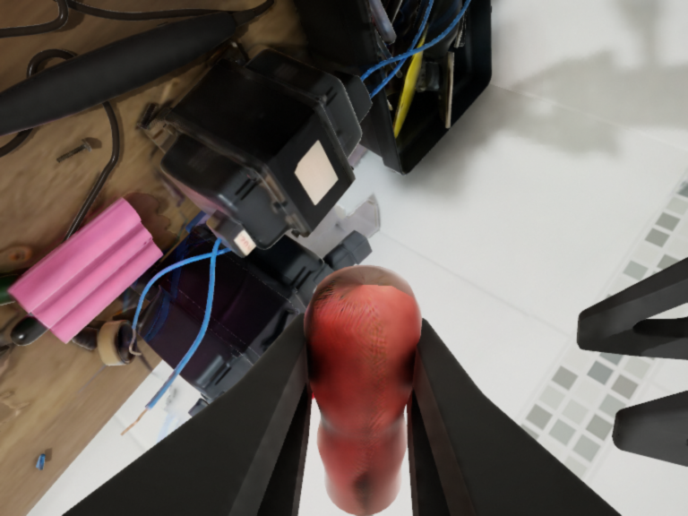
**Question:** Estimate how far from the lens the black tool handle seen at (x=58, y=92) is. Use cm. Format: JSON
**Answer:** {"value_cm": 32.3}

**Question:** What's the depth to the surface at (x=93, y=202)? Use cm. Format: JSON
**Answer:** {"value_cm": 42.0}

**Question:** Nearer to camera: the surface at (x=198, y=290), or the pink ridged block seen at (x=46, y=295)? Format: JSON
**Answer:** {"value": "pink ridged block seen at (x=46, y=295)"}

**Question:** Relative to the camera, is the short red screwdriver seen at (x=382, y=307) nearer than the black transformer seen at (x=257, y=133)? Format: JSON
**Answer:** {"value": true}

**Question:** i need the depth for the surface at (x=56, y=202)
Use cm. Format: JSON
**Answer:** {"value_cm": 39.7}

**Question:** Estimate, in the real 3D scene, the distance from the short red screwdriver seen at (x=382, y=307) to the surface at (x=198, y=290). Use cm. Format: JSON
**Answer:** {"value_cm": 39.3}

